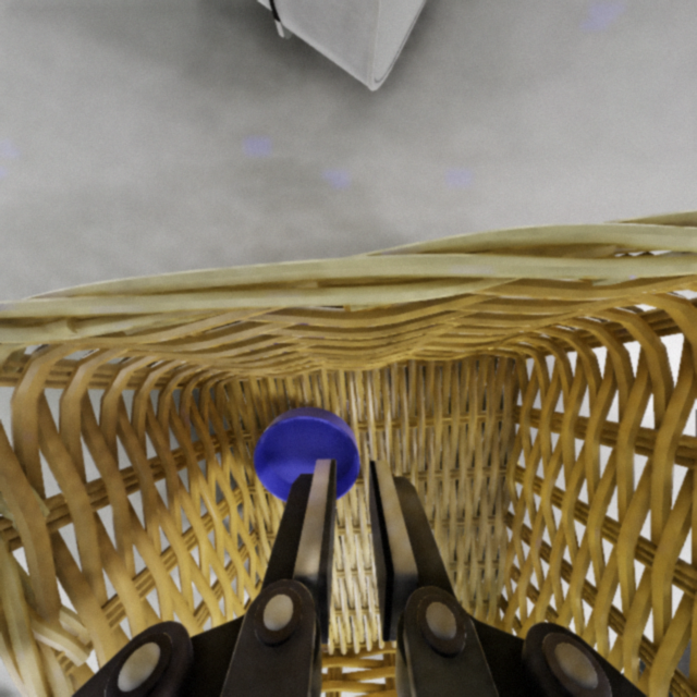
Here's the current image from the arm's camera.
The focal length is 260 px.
(1) The gripper tips — how far from the spot at (500, 204)? Report lengths in centimetres. Roughly is fine. Write numbers in words.
Solution: Eleven centimetres
(2) How far is the spot at (269, 521) from me, looking through this camera? Report lengths in centimetres. Roughly is fine. Write numbers in words.
Solution: Twelve centimetres
(3) Which way must you shift to be aligned with the spot at (269, 521): left or right?
Solution: Left
(4) In the wrist cam view, is the spot at (269, 521) up or down from where the gripper points, and by how much? Report lengths in centimetres. Roughly is fine. Write numbers in words.
Solution: Down four centimetres
(5) how far ahead along the gripper direction is the spot at (359, 477)
Report lengths in centimetres. Roughly is fine. Write numbers in words.
Solution: Two centimetres
